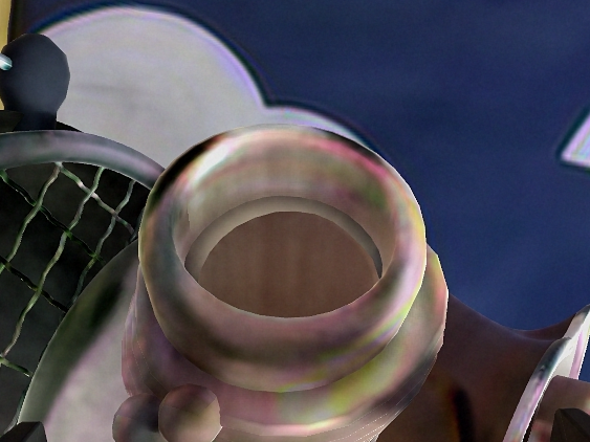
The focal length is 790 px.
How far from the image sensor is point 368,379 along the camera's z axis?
0.313ft

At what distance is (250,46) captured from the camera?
1.186 feet

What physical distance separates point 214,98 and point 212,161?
0.893 ft

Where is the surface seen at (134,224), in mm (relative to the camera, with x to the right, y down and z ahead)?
(-50, 1, 244)

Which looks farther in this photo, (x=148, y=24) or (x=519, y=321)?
(x=148, y=24)

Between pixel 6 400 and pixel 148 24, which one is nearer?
pixel 6 400

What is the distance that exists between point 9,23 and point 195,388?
33.6 cm

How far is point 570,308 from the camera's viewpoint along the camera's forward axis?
0.330m

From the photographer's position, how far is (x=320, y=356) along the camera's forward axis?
8.8cm

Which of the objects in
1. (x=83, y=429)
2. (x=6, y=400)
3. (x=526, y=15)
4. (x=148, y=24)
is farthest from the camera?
(x=148, y=24)

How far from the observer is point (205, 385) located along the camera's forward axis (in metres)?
0.095

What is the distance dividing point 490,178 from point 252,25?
0.420 ft

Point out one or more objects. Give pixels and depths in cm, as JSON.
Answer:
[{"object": "round wire grill", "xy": [7, 155], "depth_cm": 14.7}]

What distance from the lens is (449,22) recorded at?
333mm

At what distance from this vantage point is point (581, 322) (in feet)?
0.631

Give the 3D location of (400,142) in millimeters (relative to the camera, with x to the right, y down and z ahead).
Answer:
(47, -34, 349)

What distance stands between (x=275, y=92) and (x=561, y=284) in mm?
153

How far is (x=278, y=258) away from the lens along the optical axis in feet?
0.406
